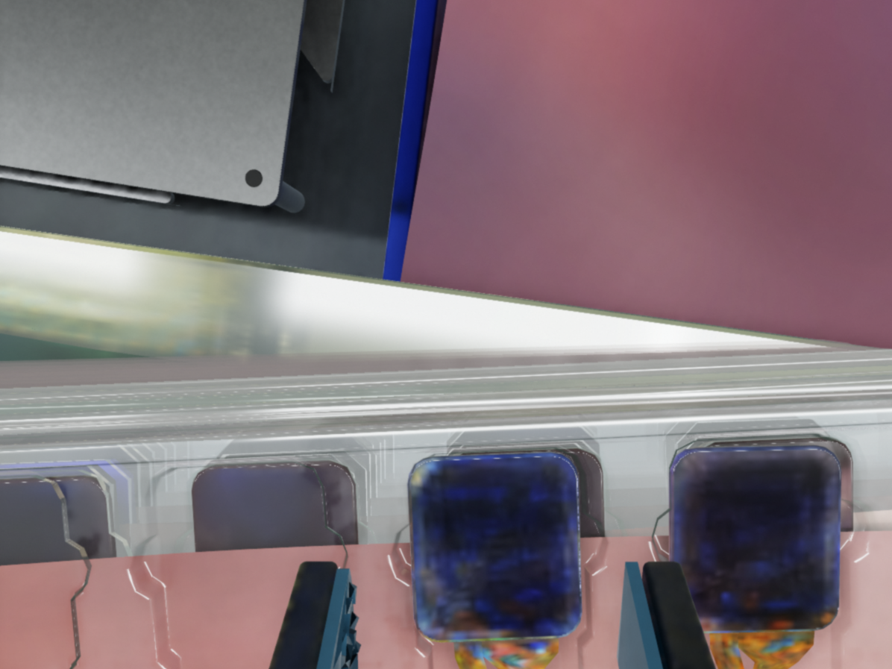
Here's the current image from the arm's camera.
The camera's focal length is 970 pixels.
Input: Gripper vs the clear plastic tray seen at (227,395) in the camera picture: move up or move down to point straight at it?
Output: Up
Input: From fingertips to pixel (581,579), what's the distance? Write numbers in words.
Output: Forty-one millimetres
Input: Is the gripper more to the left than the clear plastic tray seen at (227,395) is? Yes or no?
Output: No
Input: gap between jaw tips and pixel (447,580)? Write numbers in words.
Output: Thirty-seven millimetres
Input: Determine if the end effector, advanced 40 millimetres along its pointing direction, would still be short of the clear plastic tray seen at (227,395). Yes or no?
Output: Yes
